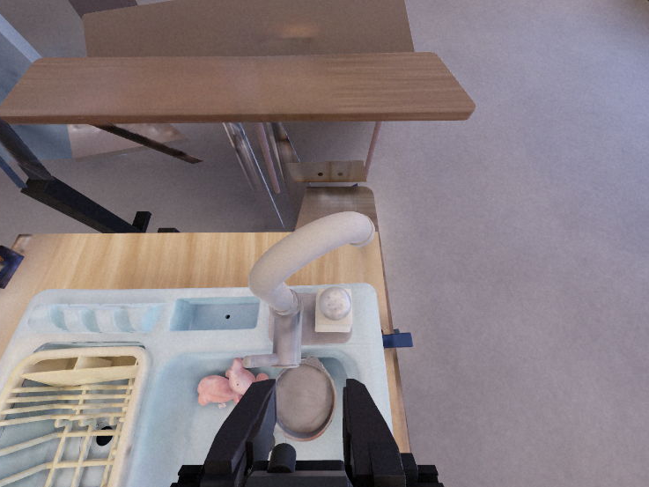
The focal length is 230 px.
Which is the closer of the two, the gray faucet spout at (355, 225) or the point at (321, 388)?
the gray faucet spout at (355, 225)

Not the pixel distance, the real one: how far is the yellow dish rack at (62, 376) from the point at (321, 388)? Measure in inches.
roughly 10.3 in

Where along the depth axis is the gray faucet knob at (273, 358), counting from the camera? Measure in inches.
roughly 7.5 in

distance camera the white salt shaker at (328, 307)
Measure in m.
roughly 0.177 m

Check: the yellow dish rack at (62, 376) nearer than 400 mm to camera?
yes

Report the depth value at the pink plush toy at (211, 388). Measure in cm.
roughly 26.6 cm

